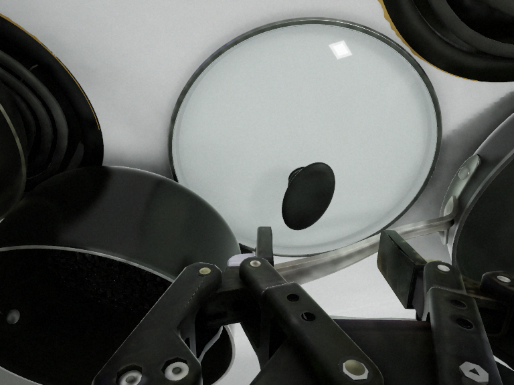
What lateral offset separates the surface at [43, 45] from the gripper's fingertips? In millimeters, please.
Left: 195 millimeters.
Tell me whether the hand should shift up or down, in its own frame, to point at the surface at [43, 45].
Up.
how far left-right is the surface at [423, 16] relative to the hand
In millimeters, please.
Right: 80 millimeters.
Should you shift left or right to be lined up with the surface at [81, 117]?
Left.
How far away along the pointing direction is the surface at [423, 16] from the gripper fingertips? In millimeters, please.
98 millimeters.
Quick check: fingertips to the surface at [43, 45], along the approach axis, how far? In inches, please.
4.0 inches.
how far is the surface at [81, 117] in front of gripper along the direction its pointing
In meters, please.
0.116 meters.
